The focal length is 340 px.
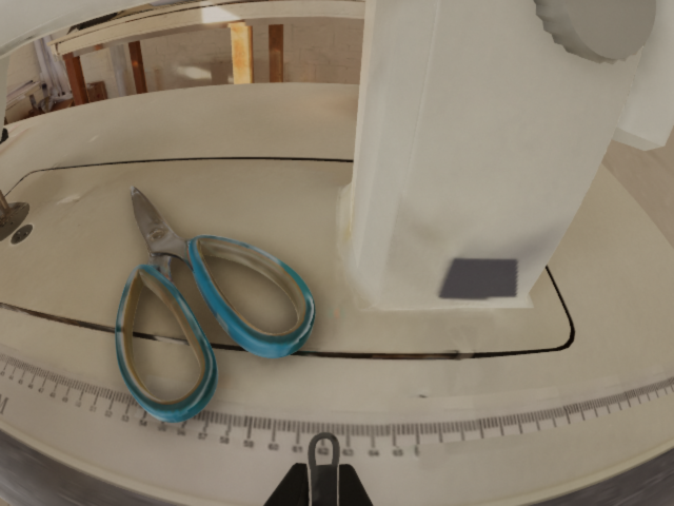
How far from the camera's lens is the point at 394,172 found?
0.403 feet

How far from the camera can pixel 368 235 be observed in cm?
15.8

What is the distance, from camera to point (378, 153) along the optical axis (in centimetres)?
12.9

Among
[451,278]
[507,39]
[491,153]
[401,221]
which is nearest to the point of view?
[507,39]

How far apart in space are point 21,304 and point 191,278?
13.3cm

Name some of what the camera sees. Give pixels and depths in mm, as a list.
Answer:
- blue handled scissors (173, 244): 187 mm
- dark grey zipper slider (326, 485): 73 mm

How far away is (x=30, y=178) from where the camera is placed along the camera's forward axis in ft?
0.88

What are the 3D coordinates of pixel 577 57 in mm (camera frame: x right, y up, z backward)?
(80, 65, -78)

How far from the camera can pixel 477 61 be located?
8.5 cm

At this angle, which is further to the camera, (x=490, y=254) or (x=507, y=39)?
(x=490, y=254)

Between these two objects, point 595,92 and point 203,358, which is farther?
point 203,358

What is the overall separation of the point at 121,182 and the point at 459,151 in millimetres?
276

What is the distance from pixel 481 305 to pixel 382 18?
14.8cm

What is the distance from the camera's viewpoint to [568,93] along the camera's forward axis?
88mm

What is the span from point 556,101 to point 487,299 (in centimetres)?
10.9

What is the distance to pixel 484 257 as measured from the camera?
0.14 m

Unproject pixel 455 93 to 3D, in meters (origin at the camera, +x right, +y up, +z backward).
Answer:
(0.037, 0.050, -0.093)

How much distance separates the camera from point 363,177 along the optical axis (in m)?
0.16
